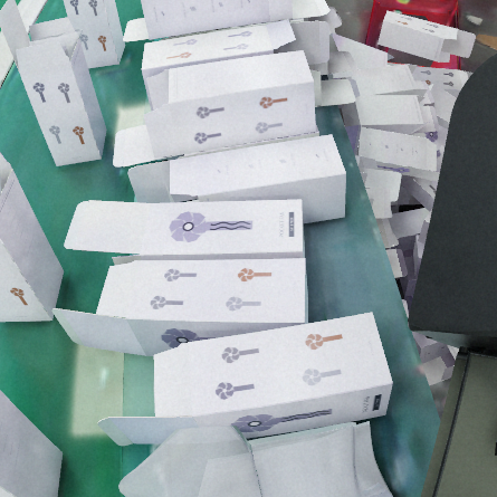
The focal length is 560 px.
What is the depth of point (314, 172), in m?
0.614
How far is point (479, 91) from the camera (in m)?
0.310
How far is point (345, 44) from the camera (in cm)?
125.9
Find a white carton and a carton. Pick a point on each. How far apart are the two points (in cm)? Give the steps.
White carton: pixel (325, 375), depth ≈ 43.8 cm
Carton: pixel (244, 91), depth ≈ 60.7 cm
Offset across the image ≈ 27.4 cm
Depth offset = 60.7 - 43.8 = 16.9 cm
Straight-line distance = sqrt(offset across the image^2 + depth offset^2) = sqrt(27.4^2 + 16.9^2) = 32.2 cm
